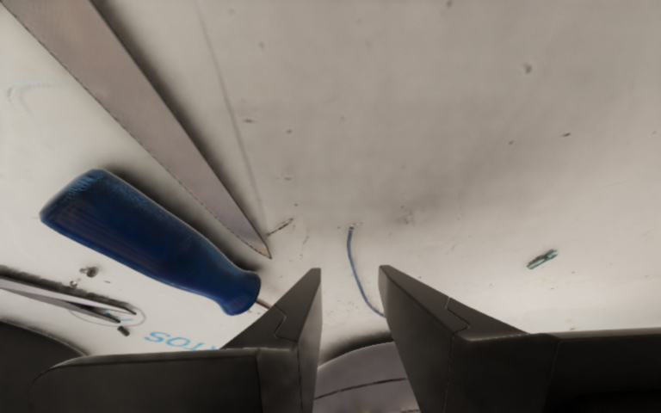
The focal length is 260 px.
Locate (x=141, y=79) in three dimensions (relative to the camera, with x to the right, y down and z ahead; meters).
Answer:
(-0.049, -0.033, 0.068)

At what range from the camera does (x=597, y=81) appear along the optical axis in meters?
0.079

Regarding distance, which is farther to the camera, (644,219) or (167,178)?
(644,219)

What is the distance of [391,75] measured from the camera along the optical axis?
2.96 inches

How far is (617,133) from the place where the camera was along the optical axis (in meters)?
0.092

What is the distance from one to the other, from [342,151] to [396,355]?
0.523ft

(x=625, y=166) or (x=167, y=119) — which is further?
(x=625, y=166)

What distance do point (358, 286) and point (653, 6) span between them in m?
0.147

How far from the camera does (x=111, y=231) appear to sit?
0.273 feet

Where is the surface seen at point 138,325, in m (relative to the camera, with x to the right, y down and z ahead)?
(-0.133, 0.083, 0.179)

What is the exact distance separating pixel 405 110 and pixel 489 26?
28 millimetres

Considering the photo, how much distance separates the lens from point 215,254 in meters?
0.113

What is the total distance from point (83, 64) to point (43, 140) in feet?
0.130

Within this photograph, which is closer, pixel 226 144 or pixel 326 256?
pixel 226 144

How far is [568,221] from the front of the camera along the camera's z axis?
0.406 feet

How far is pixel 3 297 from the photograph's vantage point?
147 millimetres

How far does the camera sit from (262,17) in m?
0.065
